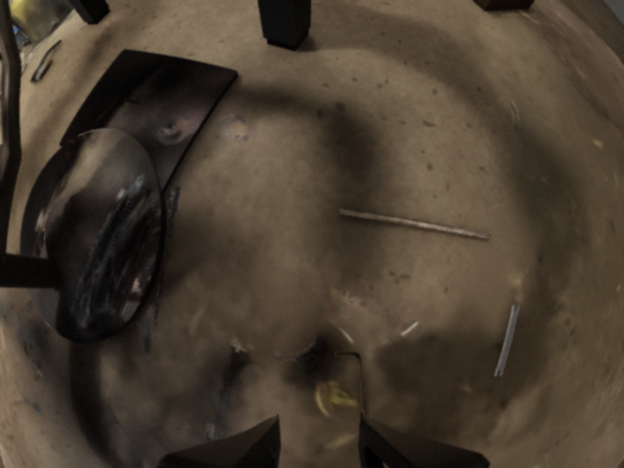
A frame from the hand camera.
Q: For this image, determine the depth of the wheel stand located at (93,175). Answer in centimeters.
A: Roughly 27.5 cm.
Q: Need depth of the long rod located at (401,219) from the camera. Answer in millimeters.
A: Roughly 292 mm.
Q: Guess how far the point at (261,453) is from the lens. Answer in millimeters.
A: Roughly 71 mm.
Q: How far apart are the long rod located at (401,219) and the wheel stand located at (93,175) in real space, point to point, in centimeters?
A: Roughly 38.6 cm.
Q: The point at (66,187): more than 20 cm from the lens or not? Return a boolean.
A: True
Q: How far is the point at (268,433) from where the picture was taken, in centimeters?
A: Roughly 8.3 cm.
